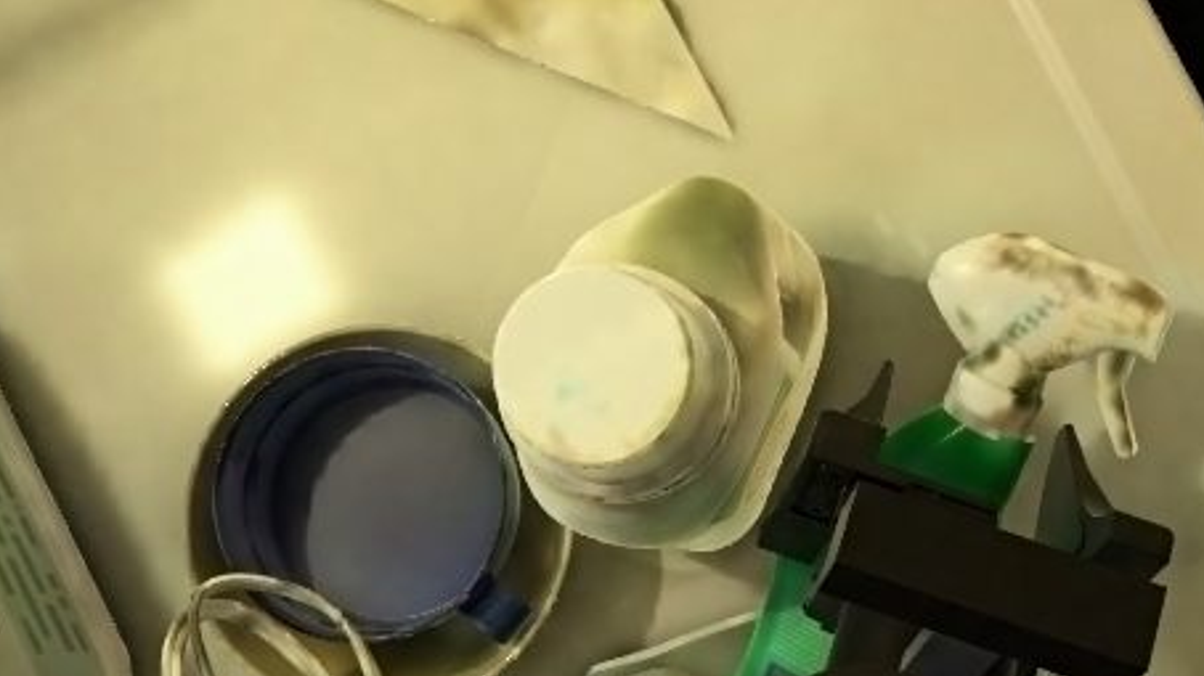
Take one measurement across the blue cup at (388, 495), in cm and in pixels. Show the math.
Actual span ≈ 11.1 cm
Opposite edges: (212, 495), (519, 495)
Span in pixels = 519 - 212 = 307 px
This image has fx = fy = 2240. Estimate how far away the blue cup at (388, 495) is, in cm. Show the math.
Depth = focal length · actual span / span in pixels = 2240 · 11.1 / 307 = 81.0 cm
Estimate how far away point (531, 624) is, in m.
0.811
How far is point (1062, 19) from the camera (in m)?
0.876
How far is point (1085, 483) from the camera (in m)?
0.739
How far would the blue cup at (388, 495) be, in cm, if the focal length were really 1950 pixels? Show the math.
Depth = focal length · actual span / span in pixels = 1950 · 11.1 / 307 = 70.5 cm
